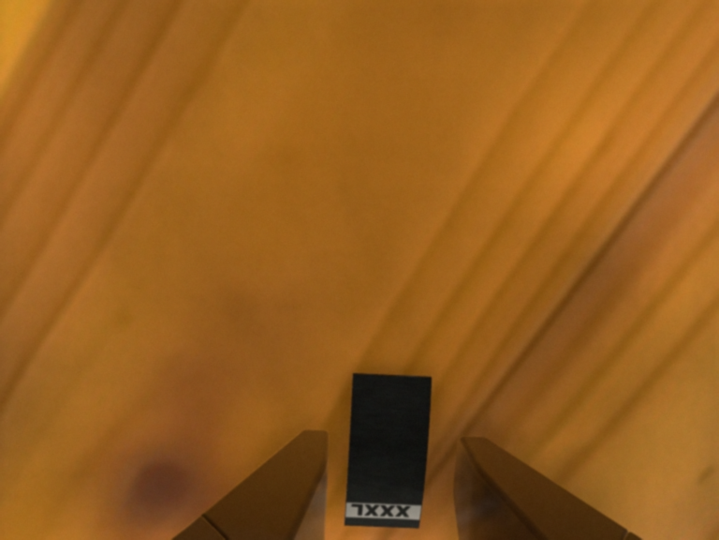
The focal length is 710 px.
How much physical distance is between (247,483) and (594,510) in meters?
0.040

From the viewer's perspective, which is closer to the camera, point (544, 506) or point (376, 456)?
point (544, 506)

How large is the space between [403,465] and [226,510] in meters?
0.043

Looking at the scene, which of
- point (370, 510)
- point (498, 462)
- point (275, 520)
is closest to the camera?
point (275, 520)

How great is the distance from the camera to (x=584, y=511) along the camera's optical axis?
8.0 centimetres

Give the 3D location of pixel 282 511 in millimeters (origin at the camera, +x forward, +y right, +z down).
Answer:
(76, -8, 26)

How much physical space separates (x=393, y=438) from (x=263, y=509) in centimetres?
3.8

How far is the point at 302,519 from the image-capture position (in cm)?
7.6

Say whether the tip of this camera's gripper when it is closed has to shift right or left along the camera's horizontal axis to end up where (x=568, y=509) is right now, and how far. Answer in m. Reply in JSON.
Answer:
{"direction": "right", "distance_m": 0.019}

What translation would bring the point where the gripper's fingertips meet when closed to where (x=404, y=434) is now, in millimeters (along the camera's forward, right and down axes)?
(1, 2, -5)

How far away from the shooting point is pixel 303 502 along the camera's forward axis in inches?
3.11

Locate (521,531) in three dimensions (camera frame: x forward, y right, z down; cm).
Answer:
(7.8, 1.8, 2.9)

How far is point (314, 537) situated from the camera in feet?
0.281

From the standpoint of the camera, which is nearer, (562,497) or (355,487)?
(562,497)

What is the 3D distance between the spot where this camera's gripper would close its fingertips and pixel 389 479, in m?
0.004

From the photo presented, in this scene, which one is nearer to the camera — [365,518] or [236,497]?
[236,497]

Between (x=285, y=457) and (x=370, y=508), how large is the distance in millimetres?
29

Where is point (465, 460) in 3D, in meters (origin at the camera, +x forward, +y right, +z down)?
(0.101, 0.015, 0.027)

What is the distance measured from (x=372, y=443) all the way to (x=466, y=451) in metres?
0.017

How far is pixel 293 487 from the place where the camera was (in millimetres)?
83

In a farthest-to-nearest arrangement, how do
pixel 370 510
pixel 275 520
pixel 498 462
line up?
1. pixel 370 510
2. pixel 498 462
3. pixel 275 520

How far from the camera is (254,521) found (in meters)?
0.073

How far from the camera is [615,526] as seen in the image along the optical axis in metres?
0.076

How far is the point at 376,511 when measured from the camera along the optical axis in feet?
0.380

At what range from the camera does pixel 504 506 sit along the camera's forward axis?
8.3 centimetres
